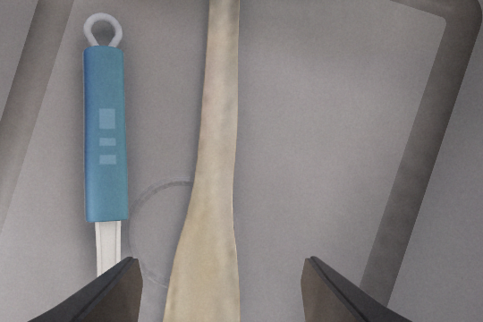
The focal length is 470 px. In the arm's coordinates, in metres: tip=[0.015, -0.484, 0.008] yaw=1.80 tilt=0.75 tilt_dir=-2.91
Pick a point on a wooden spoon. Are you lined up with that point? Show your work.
Wooden spoon: at (199, 262)
Going straight down, the gripper lands at: (223, 234)
Offset right in the image ≈ -0.009 m
Offset up in the image ≈ -0.010 m
Image right, in the arm's axes = (cos(yaw), sin(yaw)) = (cos(1.80), sin(1.80)) = (-0.227, 0.974)
Image up, in the arm's axes = (-sin(yaw), cos(yaw)) = (-0.974, -0.227)
Move = offset right × image right + offset up × image up = -0.009 × (-0.227, 0.974) + (-0.010) × (-0.974, -0.227) = (0.012, -0.006) m
Goal = tip + move = (0.015, -0.484) + (0.012, -0.006) = (0.027, -0.490) m
Distance to move = √(0.012² + (-0.006)²) = 0.013 m
Lined up (within 0.02 m)? 0.013 < 0.02, so yes
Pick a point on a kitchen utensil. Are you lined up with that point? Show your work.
Kitchen utensil: at (111, 120)
Going straight down, the gripper lands at: (223, 234)
Offset right in the image ≈ -0.037 m
Offset up in the image ≈ 0.038 m
Image right, in the arm's axes = (cos(yaw), sin(yaw)) = (cos(1.80), sin(1.80)) = (-0.227, 0.974)
Image up, in the arm's axes = (-sin(yaw), cos(yaw)) = (-0.974, -0.227)
Move = offset right × image right + offset up × image up = -0.037 × (-0.227, 0.974) + 0.038 × (-0.974, -0.227) = (-0.029, -0.045) m
Goal = tip + move = (0.015, -0.484) + (-0.029, -0.045) = (-0.014, -0.529) m
Distance to move = √((-0.029)² + (-0.045)²) = 0.054 m
Lined up (within 0.02 m)? 0.054 ≥ 0.02, so no
